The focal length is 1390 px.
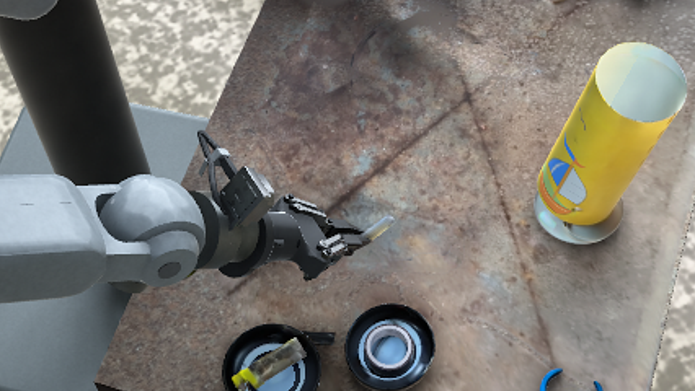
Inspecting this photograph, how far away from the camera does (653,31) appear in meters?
1.707

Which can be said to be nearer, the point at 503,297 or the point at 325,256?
the point at 325,256

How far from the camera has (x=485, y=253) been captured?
1567 millimetres

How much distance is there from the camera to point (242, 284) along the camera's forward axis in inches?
61.53

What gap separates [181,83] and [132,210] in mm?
1510

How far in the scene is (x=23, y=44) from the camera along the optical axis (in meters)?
1.651

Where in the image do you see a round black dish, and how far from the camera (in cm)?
[420,336], 150.8 cm

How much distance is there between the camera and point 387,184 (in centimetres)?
161.7

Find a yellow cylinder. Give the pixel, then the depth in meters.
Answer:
(594,153), 1.418 meters

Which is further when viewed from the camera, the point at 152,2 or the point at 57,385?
the point at 152,2

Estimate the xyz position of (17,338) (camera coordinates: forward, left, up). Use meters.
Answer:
(2.168, 0.515, -0.223)

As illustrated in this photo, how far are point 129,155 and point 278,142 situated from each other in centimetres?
34.8

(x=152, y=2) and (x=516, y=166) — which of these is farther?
(x=152, y=2)

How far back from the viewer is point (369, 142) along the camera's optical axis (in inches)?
64.90

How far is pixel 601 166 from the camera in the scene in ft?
4.698

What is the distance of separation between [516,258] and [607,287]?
106mm

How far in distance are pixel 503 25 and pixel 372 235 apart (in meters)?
0.380

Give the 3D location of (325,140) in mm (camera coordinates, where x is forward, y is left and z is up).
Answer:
(1652, 26, 65)

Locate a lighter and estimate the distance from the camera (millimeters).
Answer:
(268, 365), 1492 millimeters

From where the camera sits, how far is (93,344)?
2.156m
